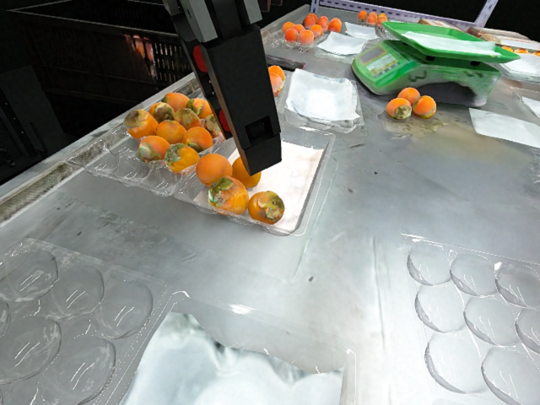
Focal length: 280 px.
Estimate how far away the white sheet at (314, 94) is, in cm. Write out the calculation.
Physical size ≈ 13.6 cm
Endpoints: (289, 90), (356, 103)
Size in the image = √((356 - 289)² + (103 - 90)²) = 68 px
Distance = focal length · physical size / size in the image = 280 · 13.6 / 68 = 56.0 cm
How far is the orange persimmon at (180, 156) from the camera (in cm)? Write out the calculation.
Physical size ≈ 3.7 cm
Endpoints: (169, 168), (190, 147)
Size in the image = √((190 - 169)² + (168 - 147)²) = 30 px
Distance = focal length · physical size / size in the image = 280 · 3.7 / 30 = 34.5 cm
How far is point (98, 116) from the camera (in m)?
0.99
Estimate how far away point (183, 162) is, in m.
0.35
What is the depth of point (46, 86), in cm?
92.9
